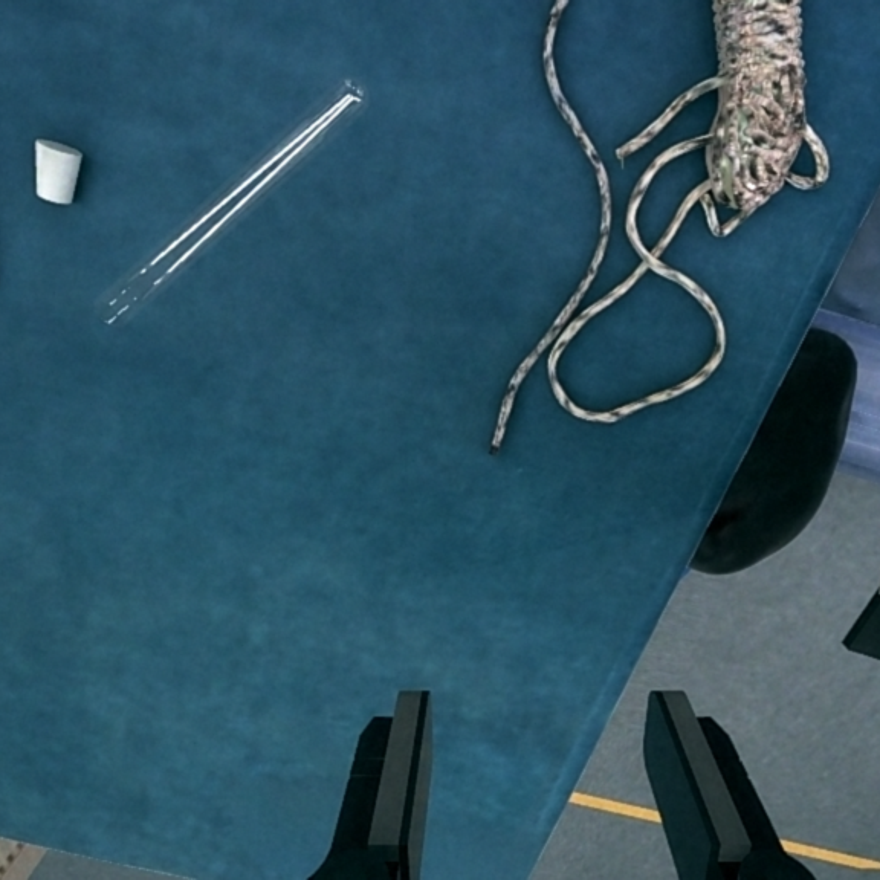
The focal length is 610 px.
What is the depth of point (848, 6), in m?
0.308
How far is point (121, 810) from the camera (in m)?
0.497
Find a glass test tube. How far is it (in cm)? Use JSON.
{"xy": [199, 225], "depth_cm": 32.4}
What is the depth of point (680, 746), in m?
0.119
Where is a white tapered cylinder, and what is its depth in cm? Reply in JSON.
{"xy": [51, 184], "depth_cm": 31.9}
